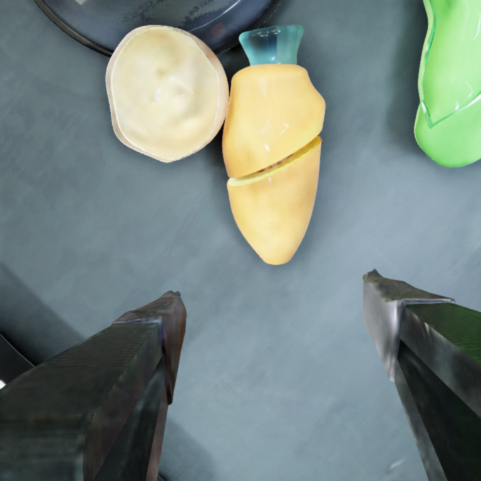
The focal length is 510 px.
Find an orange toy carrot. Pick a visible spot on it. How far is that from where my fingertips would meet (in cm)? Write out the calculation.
Where the fingertips would meet: pixel (270, 286), depth ≈ 15.1 cm
Orange toy carrot: pixel (260, 113), depth ≈ 16.5 cm
Forward = object depth - fingertip depth = 16.5 - 15.1 = 1.4 cm
Right of the fingertips ≈ -0.2 cm
Down from the fingertips ≈ -5.5 cm
Total distance = sqrt(forward^2 + right^2 + down^2) = sqrt(1.4^2 + (-0.2)^2 + (-5.5)^2) = 5.7 cm
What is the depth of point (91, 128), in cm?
20.1
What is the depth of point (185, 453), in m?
0.228
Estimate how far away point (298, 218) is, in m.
0.180
